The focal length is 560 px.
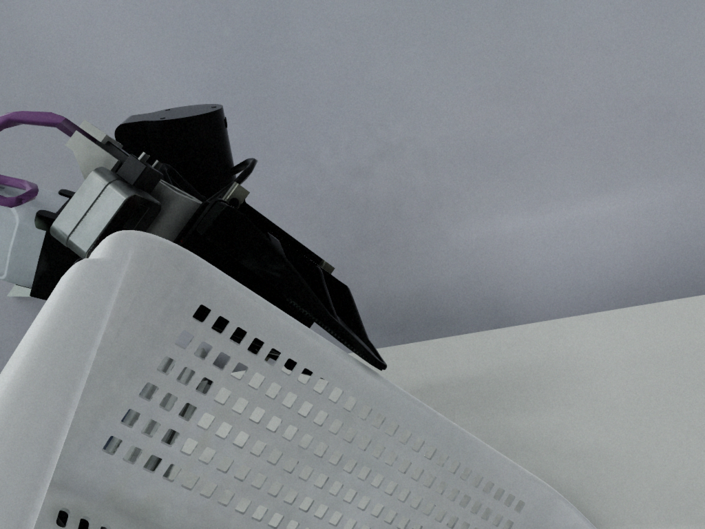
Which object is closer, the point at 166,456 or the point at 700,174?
the point at 166,456

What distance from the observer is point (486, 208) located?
2.058ft

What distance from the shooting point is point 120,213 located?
0.889 ft

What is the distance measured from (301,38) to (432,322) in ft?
1.22

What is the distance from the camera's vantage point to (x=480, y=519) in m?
0.34

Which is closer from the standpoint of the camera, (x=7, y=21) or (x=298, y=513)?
(x=298, y=513)

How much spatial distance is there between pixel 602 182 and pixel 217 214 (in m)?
0.46

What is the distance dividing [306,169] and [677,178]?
39.7cm

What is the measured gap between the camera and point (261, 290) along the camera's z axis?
0.34 metres

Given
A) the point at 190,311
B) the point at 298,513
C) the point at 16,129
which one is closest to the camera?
the point at 190,311

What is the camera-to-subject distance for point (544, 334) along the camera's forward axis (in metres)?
0.60

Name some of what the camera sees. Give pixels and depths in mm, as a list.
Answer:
- white plastic basket [109, 353]: 235 mm

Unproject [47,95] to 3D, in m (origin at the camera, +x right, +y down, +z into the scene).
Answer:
(-0.338, -0.187, 0.617)

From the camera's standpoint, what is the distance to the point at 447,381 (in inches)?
22.73

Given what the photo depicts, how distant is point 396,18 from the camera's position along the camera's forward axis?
0.54m

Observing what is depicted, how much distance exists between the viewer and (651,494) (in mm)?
411

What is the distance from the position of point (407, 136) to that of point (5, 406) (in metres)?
0.54

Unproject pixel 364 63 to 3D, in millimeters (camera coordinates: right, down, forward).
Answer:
(12, -204, 564)
